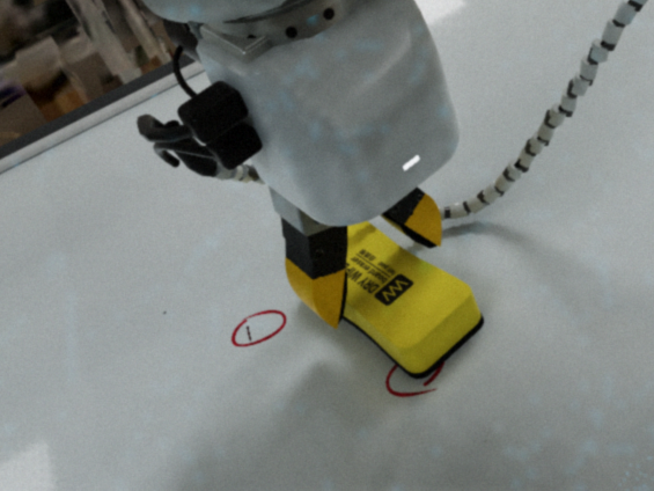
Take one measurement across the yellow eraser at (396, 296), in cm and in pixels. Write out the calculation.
Actual size ≈ 5.2 cm
Opposite edges: (364, 335), (426, 262)
Size in pixels = √((426 - 364)² + (335 - 262)²) = 96 px
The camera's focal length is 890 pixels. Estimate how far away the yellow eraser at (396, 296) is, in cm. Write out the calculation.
Distance from the camera = focal length × actual size / size in pixels = 890 × 5.2 / 96 = 48.2 cm
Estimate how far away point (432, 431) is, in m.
0.429
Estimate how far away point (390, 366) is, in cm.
46.7
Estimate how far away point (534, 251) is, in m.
0.496
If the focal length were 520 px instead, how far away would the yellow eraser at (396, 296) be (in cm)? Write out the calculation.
Distance from the camera = focal length × actual size / size in pixels = 520 × 5.2 / 96 = 28.2 cm
